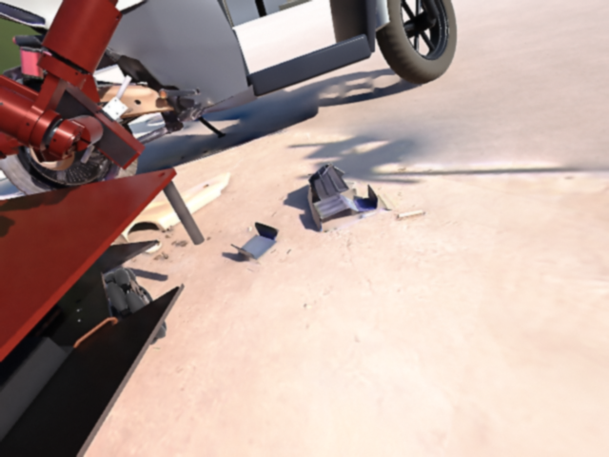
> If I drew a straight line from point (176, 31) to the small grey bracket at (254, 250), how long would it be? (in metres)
0.692 metres
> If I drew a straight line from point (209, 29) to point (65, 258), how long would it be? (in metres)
0.862 metres
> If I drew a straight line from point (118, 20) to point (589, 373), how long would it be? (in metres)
0.715 metres
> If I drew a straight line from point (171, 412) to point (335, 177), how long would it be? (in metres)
0.554 metres
